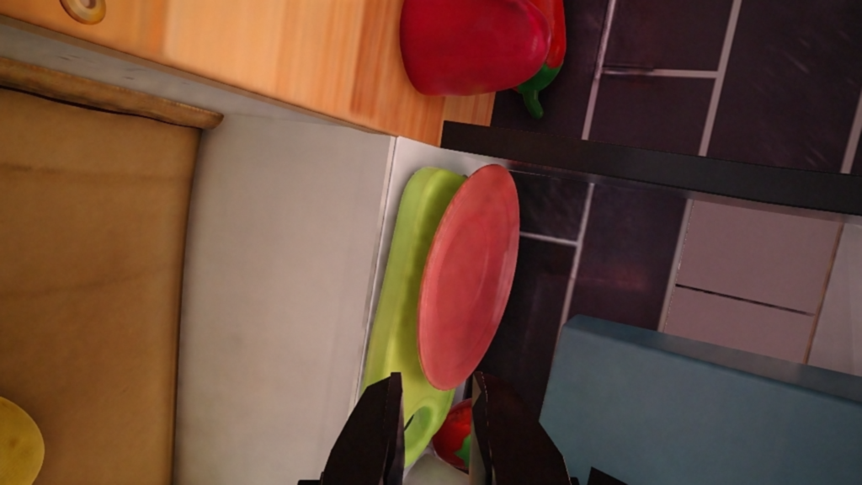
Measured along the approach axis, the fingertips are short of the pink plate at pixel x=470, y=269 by 0.08 m.
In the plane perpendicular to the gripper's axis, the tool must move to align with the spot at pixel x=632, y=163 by 0.07 m right and 0.06 m up.
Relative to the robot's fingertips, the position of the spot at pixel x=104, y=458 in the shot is lower.
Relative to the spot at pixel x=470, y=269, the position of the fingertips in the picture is lower.
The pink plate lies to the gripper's right.
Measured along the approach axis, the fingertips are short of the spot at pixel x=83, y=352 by 0.04 m.
